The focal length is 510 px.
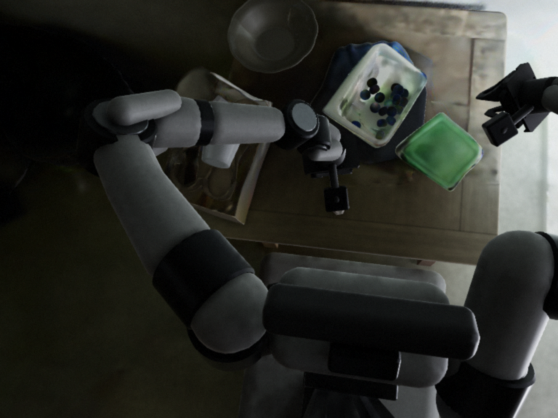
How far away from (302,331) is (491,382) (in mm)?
243

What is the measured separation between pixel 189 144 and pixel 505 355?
0.456 meters

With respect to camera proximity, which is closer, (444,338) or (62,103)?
(444,338)

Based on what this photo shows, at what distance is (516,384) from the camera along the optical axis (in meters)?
0.535

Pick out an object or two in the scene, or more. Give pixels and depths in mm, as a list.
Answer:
- green lid (431, 149): 1023 mm
- round bowl (277, 32): 1199 mm

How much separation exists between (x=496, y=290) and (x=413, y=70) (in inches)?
26.54

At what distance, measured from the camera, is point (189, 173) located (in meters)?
1.073

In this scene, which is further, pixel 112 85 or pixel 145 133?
pixel 112 85

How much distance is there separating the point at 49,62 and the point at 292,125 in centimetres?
100.3

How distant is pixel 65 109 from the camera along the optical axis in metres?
1.441

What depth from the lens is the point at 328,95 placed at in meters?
1.141

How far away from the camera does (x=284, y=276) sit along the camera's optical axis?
590mm

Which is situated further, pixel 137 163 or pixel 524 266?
pixel 137 163

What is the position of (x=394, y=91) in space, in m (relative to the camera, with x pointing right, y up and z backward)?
(0.252, 0.257, -1.108)

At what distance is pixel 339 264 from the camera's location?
1290 millimetres

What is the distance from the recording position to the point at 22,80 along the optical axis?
4.678 feet

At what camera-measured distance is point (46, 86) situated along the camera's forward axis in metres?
1.459

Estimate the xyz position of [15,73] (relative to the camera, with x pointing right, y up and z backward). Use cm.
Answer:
(-73.0, 37.6, -141.3)
